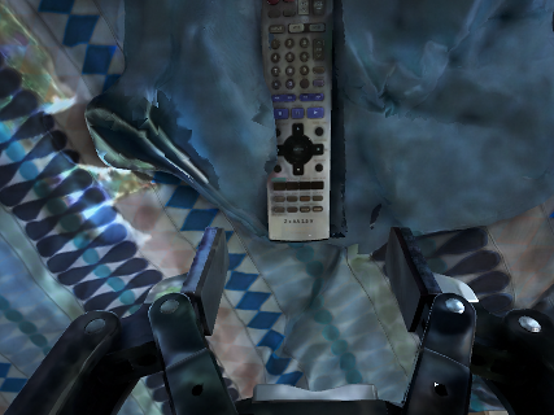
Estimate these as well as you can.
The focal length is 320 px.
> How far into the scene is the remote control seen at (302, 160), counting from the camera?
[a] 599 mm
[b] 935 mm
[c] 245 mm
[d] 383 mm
c
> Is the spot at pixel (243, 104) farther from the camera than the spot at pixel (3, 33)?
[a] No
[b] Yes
a
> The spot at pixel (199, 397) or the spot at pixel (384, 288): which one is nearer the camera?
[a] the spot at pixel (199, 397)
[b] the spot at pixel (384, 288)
a
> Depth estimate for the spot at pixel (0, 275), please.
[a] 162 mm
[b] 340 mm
b
